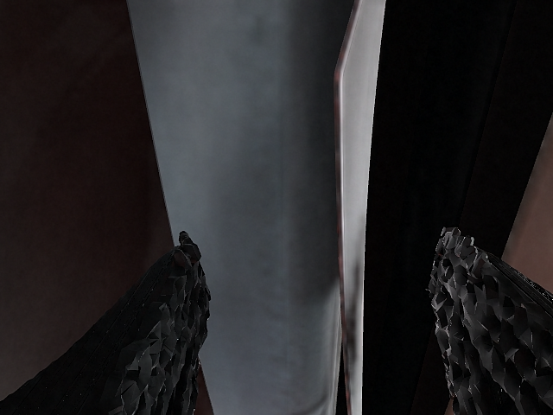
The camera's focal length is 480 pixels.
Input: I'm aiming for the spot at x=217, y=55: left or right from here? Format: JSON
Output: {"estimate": "left"}
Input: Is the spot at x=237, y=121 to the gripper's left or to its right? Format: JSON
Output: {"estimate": "left"}
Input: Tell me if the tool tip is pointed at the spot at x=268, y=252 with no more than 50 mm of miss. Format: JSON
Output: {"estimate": true}
